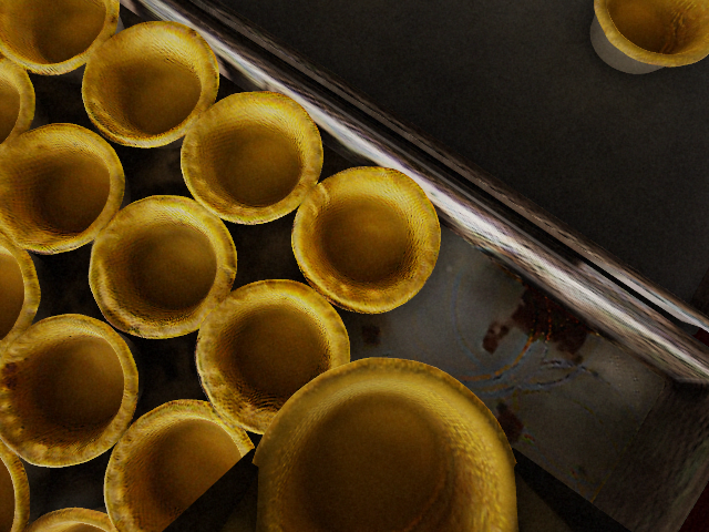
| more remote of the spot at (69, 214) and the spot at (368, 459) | spot at (69, 214) |
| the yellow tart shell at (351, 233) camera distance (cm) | 15.6 |
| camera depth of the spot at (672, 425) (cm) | 13.8 |
